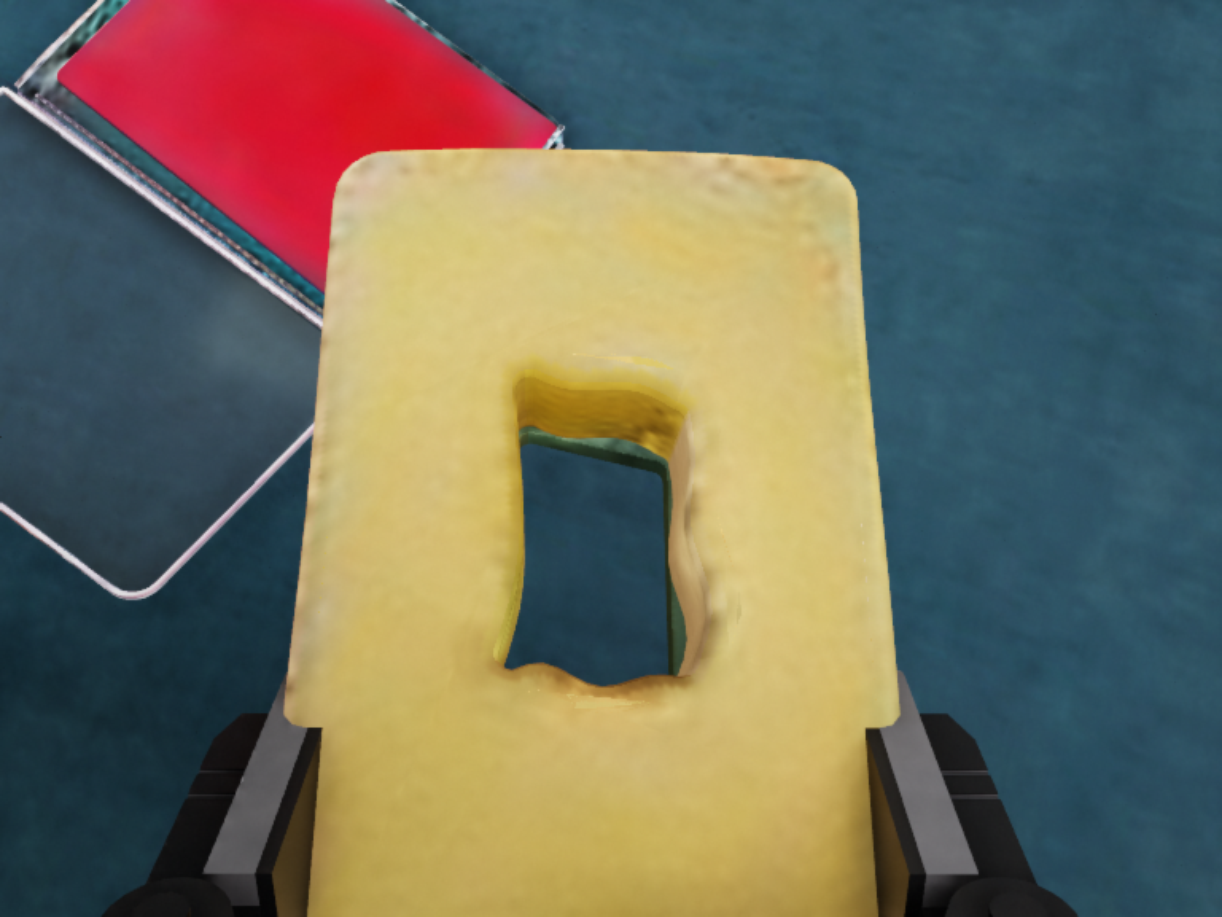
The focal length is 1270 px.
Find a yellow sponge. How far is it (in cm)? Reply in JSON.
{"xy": [406, 570], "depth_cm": 14.7}
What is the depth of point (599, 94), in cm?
34.5
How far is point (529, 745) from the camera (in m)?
0.140
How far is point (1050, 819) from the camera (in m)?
0.300
